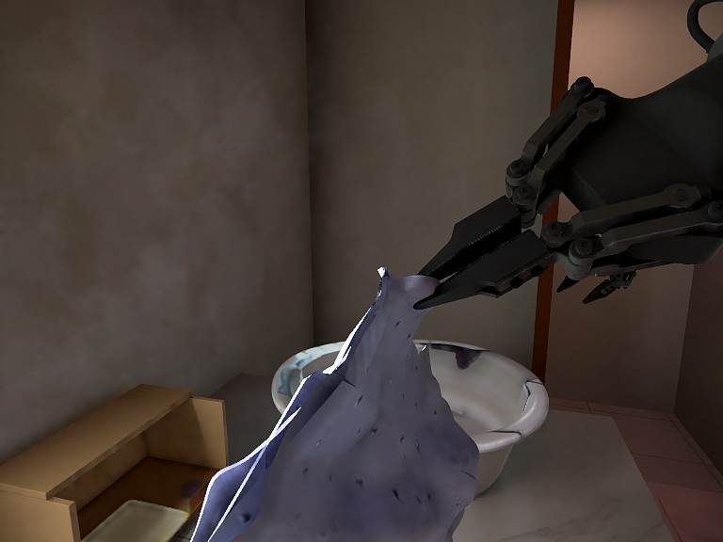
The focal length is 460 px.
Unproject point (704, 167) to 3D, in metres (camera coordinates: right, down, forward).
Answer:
(0.134, -0.041, 0.178)

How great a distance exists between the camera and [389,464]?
20.8 cm

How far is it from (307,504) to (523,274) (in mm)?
126

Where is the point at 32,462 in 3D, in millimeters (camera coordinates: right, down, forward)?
(-461, 269, 640)

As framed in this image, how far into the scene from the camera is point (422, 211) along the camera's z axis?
168.6 centimetres

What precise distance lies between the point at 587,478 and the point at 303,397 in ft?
2.857

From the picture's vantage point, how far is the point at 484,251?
21.0 centimetres

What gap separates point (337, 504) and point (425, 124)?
62.51 inches

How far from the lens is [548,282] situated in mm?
1606

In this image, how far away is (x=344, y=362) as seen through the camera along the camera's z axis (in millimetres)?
182

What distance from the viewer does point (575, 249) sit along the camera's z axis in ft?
0.599

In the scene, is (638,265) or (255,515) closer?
(255,515)

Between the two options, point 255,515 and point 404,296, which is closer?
point 255,515

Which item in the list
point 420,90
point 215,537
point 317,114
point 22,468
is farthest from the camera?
point 317,114

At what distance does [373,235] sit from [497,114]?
24.04 inches

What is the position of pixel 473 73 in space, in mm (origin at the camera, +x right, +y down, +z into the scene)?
(379, -671, 1553)

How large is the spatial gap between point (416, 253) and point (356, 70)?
703 millimetres

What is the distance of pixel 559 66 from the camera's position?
1.472 meters

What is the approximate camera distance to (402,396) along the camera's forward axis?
229mm

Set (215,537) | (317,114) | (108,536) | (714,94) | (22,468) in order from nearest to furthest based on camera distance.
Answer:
1. (215,537)
2. (714,94)
3. (22,468)
4. (108,536)
5. (317,114)

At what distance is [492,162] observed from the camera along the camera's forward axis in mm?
1589

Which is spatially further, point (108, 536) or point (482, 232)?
point (108, 536)

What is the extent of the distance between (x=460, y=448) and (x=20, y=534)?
66.6 cm
